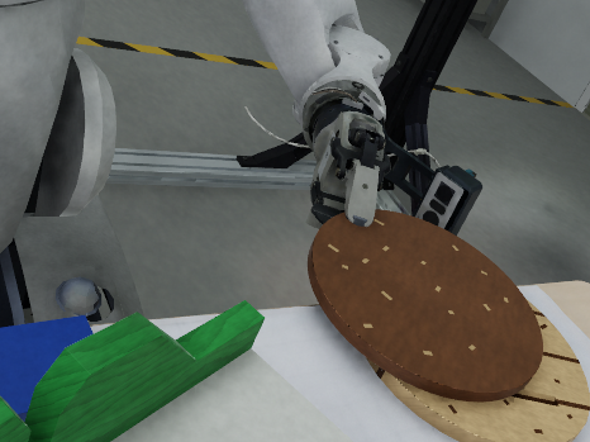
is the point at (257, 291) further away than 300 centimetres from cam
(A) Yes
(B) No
B

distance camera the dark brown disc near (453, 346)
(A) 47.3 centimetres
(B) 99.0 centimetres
A

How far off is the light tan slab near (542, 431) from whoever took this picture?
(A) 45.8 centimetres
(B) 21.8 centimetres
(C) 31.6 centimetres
A

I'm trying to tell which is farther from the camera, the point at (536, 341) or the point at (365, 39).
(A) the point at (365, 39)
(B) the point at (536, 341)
A

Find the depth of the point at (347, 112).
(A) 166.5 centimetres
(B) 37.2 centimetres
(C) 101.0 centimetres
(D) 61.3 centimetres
D

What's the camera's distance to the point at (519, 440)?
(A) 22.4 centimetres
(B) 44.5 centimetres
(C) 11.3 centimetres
B

